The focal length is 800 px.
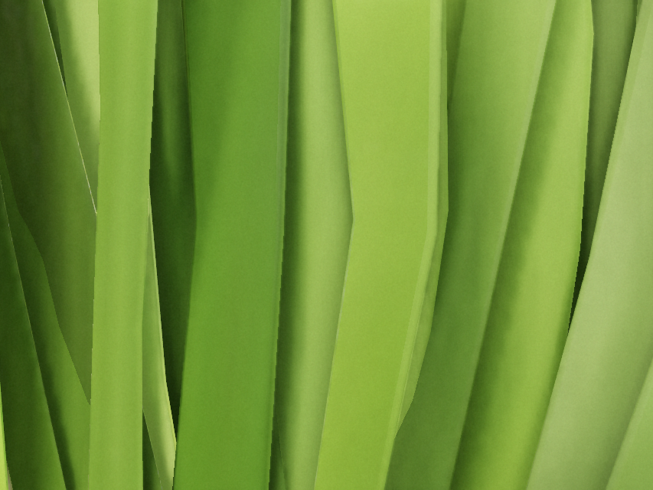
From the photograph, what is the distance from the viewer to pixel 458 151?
2.35 inches

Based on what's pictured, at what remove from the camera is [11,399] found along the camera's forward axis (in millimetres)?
70

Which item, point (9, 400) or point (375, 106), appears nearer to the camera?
point (375, 106)

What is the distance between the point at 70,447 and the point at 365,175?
39 millimetres

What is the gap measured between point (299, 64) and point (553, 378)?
0.031 metres

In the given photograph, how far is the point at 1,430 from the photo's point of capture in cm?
6.1

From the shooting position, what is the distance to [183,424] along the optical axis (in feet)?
0.210

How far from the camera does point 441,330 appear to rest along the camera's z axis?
0.199 ft

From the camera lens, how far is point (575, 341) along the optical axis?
0.060 meters

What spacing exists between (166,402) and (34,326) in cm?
1.5

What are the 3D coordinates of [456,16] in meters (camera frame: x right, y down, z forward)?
(0.010, -0.017, 0.061)

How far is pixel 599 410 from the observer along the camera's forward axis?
0.059m

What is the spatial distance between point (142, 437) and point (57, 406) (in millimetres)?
13

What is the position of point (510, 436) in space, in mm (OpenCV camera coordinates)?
(15, 16, 64)

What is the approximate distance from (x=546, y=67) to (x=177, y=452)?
0.042 meters

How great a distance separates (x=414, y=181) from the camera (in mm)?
47

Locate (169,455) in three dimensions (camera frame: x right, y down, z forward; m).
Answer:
(-0.013, 0.017, 0.066)

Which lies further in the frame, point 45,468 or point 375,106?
point 45,468

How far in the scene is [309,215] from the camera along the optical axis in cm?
6.0
